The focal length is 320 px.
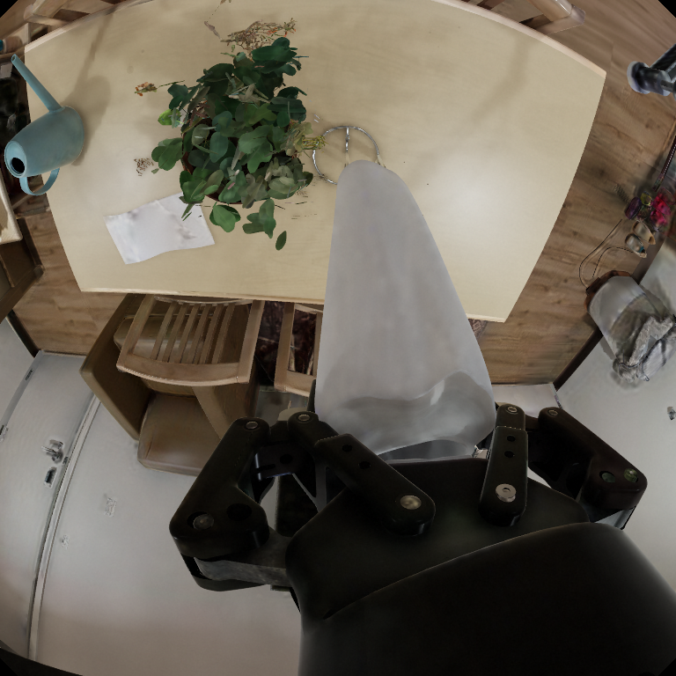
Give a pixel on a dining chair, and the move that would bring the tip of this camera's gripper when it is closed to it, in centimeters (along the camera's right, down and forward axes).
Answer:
(123, 363), offset (-72.0, 5.6, 70.5)

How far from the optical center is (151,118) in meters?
0.464

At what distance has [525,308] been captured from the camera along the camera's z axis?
1.772 meters

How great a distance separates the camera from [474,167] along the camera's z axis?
55.6cm

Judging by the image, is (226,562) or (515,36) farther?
(515,36)

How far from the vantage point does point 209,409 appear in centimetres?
136.7

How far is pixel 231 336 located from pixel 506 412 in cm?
150.2

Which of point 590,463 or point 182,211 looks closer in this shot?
point 590,463

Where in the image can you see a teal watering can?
(37, 141)

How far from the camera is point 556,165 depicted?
1.716ft

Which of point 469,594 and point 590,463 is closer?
point 469,594

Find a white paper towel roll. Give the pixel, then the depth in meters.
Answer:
[383,303], 0.130 meters

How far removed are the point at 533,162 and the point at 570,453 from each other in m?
0.694

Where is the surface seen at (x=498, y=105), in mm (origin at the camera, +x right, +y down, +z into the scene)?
(313, -453, 453)

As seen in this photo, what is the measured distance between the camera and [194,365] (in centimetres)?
92.7

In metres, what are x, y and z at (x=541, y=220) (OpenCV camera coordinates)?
(0.489, -0.282, 0.627)

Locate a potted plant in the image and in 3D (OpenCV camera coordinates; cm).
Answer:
(243,109), at (-13.3, -32.0, 35.7)

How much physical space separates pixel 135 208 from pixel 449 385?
784 millimetres

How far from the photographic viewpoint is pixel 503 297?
2.627 feet

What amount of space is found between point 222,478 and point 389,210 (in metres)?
0.184

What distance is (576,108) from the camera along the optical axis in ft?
1.378
